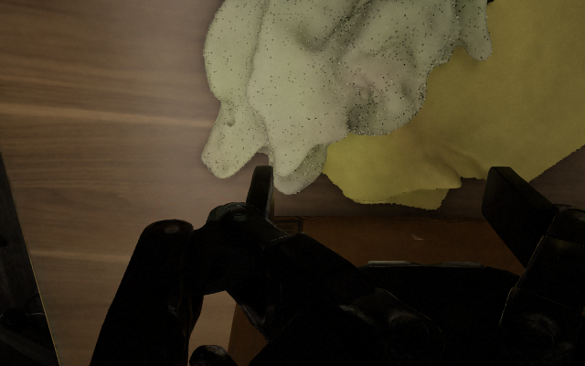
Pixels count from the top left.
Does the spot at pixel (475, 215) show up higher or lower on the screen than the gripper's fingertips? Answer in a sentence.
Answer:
The spot at pixel (475, 215) is lower in the image.
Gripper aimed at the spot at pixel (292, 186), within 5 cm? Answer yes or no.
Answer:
no
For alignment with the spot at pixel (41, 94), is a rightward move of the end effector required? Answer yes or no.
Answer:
no
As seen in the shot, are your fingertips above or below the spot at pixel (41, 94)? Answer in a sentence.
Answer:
In the shot, the fingertips are below the spot at pixel (41, 94).
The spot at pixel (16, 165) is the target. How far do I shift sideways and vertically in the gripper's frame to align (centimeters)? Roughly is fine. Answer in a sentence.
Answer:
Move the gripper 30 cm to the left and 8 cm down.
